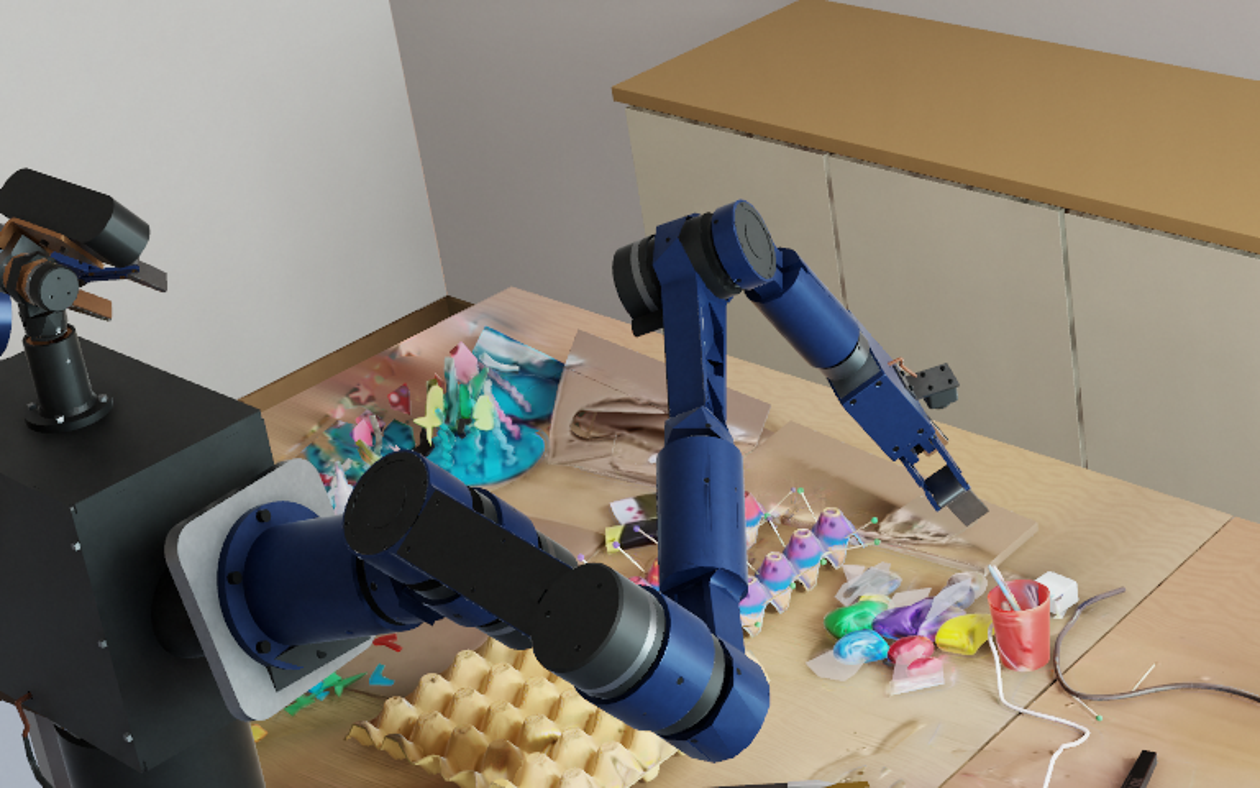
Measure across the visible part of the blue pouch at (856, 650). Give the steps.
Real span ≈ 7.3 cm
Edge pixels: (815, 673), (880, 638)
Apparent span = √((880 - 815)² + (673 - 638)²) = 74 px
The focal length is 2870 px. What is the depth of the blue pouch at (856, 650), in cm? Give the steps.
Depth = focal length × real span / apparent span = 2870 × 7.3 / 74 = 283.1 cm
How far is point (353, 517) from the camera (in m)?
2.03
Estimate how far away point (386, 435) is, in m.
3.40
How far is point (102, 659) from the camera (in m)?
2.23
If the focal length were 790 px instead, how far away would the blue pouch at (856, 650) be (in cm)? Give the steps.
Depth = focal length × real span / apparent span = 790 × 7.3 / 74 = 77.9 cm
